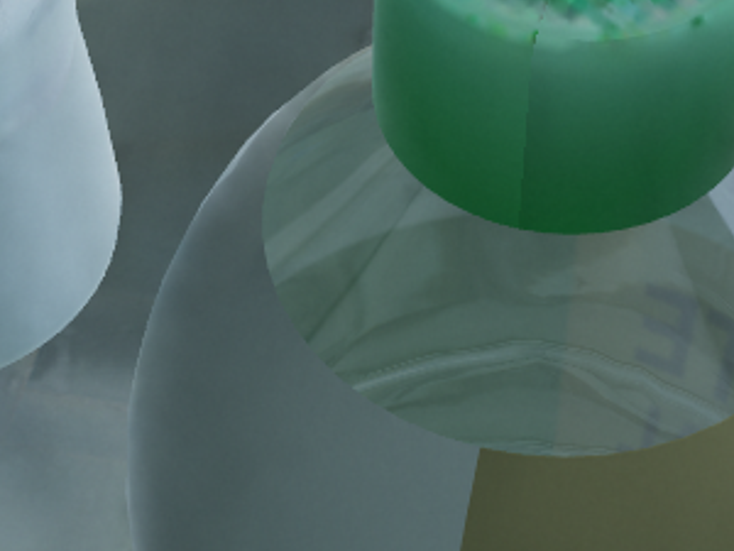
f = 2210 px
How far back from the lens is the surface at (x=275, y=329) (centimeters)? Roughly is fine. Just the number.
20
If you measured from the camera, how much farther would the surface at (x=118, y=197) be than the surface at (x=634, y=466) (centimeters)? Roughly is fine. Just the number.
33
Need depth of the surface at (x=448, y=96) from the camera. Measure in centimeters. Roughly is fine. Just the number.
17
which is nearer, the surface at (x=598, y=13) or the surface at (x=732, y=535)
surface at (x=598, y=13)
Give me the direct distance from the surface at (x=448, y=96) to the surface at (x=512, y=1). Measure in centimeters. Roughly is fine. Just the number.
1
